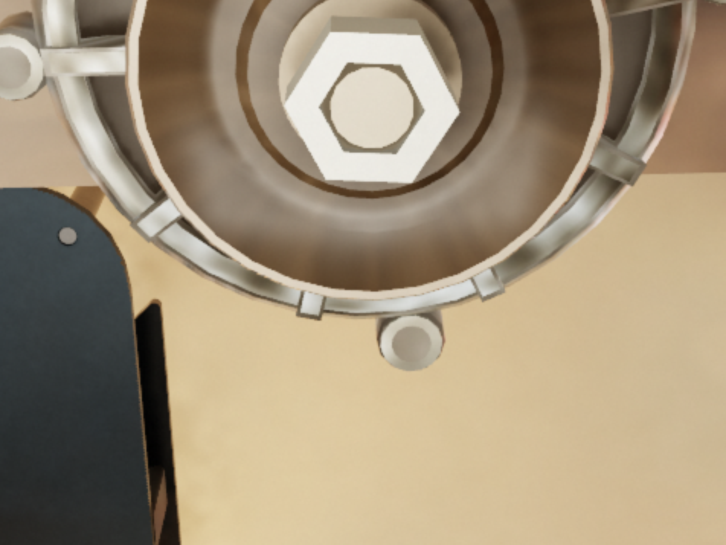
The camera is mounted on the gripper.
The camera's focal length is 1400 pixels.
Tell me how far into the scene the silver nut at (395, 46) sits, measured from the camera. Measure in cm. Digits only. 19.5
Checking: how far is the silver nut at (395, 46) from the point at (432, 328) in cm? Digits only. 9.4
Which has the larger distance to the camera, the point at (192, 118) or the point at (130, 521)? point at (130, 521)
Which has the lower depth value, the point at (572, 92) or the point at (392, 356)? point at (572, 92)
Give the 3D distance separating the point at (192, 118) and the point at (392, 356). Measure in cm. Digits only. 8.0
Estimate the camera's range to the point at (109, 272). Measure in cm. Digits only. 87.9
